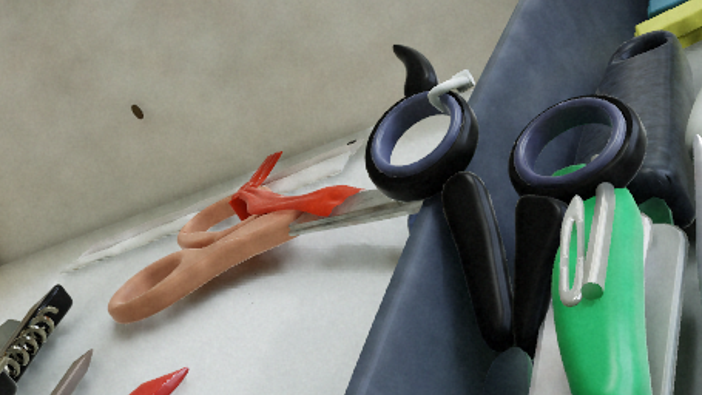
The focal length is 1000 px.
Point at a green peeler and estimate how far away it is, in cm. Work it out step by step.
Location: (610, 297)
Edges: (554, 322), (644, 318)
Apparent span = √((644 - 554)² + (322 - 318)²) = 90 px
True span ≈ 1.4 cm
Distance = focal length · true span / apparent span = 1000 · 1.4 / 90 = 15.6 cm
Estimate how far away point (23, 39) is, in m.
0.53
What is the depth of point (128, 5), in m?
0.49
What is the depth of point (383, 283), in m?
0.32
